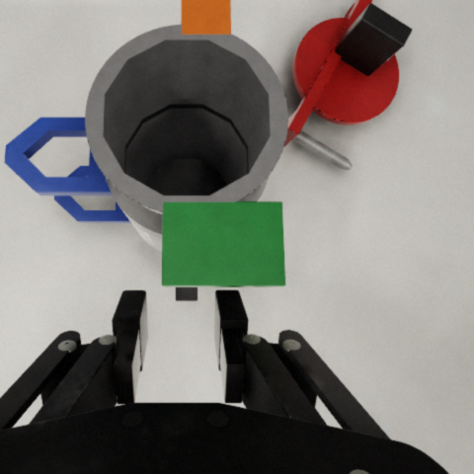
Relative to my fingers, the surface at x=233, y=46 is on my right.
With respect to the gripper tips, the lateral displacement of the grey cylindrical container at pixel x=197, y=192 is 0.3 inches right.
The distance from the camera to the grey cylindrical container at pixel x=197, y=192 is 7.4 inches.
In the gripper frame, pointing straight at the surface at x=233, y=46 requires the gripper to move up.
